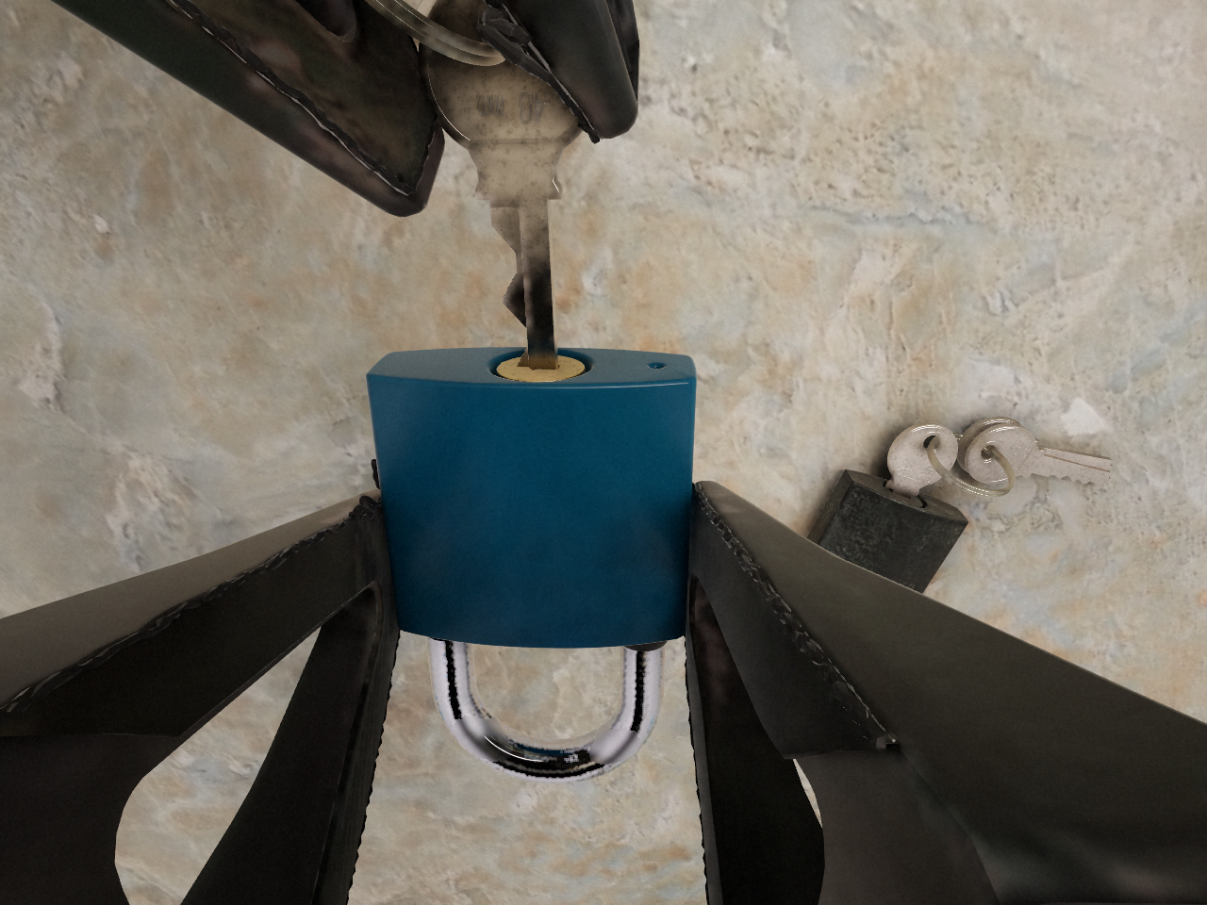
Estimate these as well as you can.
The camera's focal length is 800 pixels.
Operator: How far from the camera would you say the keys at (984, 447) is? (Unit: centimeters) Return JSON.
Robot: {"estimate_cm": 19.2}
Operator: In the real world, how wide is the blue padlock at (476, 524)? (Unit: centimeters) Return JSON.
Robot: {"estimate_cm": 3.6}
